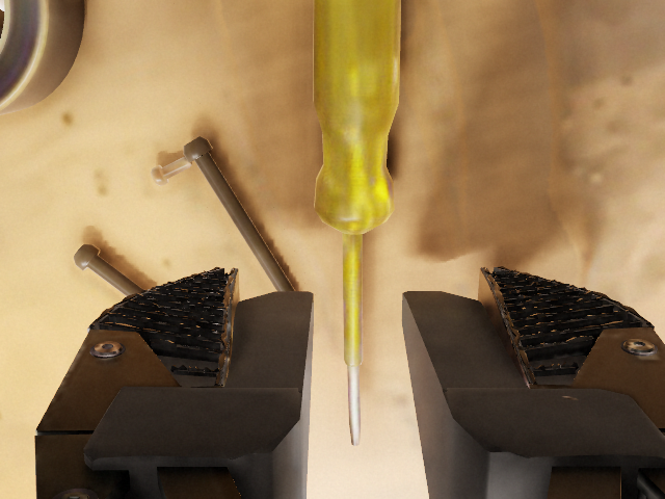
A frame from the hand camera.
[INFO] depth of the short screw at (177, 166): 7.6 inches
[INFO] the point at (644, 398) depth from viewpoint: 4.4 inches
[INFO] lens-to-yellow handled screwdriver at (369, 30) distance: 6.3 inches
[INFO] farther one between the point at (168, 74) and the point at (482, 295): The point at (168, 74)
[INFO] the point at (177, 153) vs the point at (614, 398) closest: The point at (614, 398)
